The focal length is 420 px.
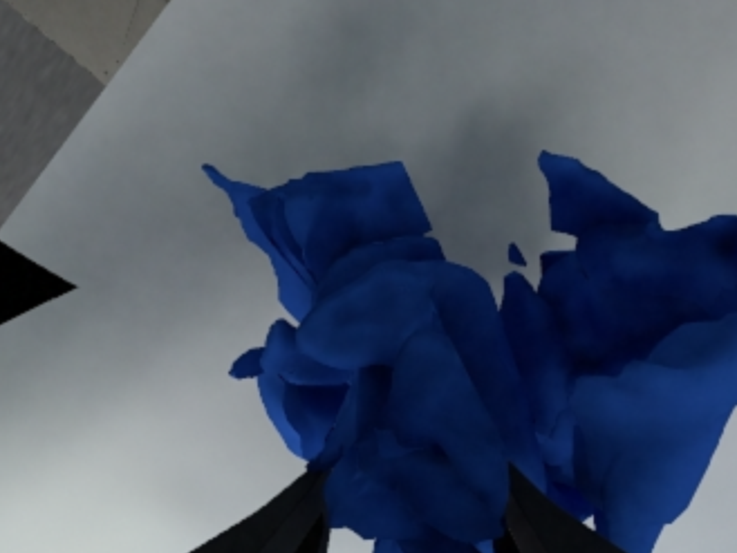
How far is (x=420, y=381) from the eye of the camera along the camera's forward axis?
93mm

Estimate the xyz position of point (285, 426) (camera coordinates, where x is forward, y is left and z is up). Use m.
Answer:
(0.156, 0.026, -0.056)

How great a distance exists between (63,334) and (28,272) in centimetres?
33.1

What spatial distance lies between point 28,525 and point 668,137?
1.714 ft

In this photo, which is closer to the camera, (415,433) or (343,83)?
(415,433)

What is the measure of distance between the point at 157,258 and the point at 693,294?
26.8 cm

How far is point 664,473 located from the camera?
0.07 metres

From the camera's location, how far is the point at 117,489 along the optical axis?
13.27 inches

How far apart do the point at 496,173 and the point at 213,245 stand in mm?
169

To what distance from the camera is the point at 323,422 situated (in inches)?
5.80

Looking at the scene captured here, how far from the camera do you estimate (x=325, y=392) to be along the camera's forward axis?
15.1 centimetres

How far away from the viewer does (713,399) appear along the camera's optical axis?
0.05 metres

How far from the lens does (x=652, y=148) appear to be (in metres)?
0.22

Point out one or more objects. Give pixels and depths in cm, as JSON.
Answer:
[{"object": "blue towel", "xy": [455, 370], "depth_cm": 9.0}]

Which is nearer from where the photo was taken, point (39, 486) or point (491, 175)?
point (491, 175)

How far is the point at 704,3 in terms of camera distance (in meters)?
0.19

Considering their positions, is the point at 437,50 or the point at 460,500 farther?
the point at 437,50

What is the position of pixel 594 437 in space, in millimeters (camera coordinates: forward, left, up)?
(65, -40, -28)
